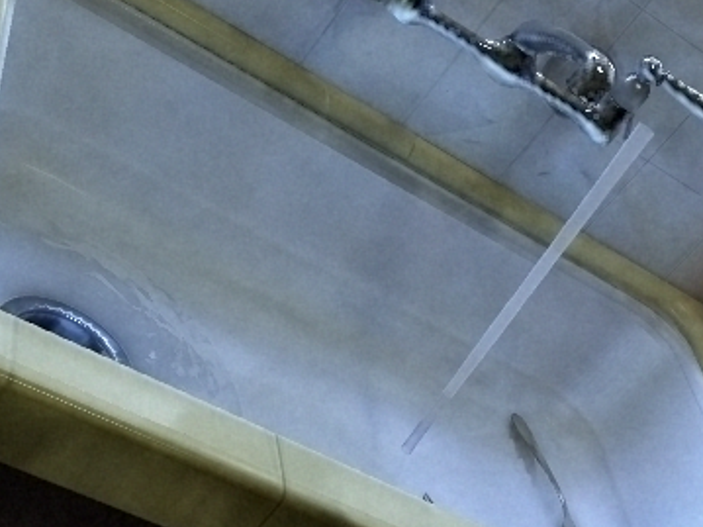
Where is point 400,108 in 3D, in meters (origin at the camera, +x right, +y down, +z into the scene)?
(0.044, -0.135, 1.266)

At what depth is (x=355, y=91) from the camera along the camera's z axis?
1.251 metres

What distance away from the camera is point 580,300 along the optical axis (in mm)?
1365

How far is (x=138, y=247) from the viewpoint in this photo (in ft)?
3.934

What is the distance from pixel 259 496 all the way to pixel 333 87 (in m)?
0.578

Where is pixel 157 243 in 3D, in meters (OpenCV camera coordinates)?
(-0.163, -0.016, 1.212)

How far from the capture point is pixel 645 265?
4.571ft

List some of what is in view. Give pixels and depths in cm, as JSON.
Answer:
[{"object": "faucet spout", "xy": [596, 81], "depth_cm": 99.2}]

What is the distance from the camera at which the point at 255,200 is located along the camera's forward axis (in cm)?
123.5

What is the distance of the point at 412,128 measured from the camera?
1278 millimetres

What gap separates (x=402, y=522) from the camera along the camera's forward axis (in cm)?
78.6

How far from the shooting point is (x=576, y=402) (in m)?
1.381
